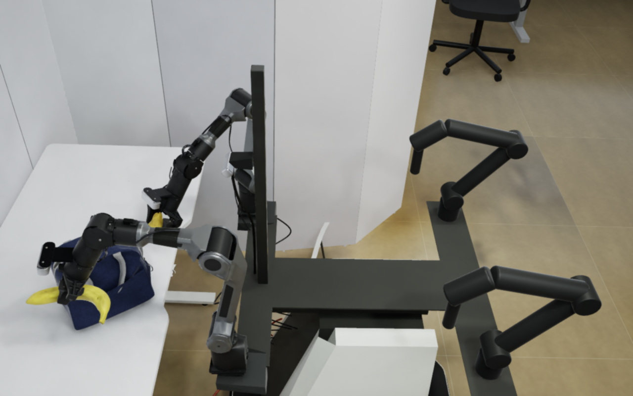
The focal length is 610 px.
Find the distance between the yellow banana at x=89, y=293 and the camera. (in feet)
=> 4.6
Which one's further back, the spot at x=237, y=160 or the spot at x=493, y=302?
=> spot at x=493, y=302
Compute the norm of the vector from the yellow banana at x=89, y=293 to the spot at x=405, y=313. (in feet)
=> 3.1
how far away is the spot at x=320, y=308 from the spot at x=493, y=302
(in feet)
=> 4.3
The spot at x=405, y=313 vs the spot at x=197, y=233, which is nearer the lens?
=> spot at x=197, y=233
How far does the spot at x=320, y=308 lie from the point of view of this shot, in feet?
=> 5.9
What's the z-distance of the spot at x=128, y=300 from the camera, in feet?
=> 5.6
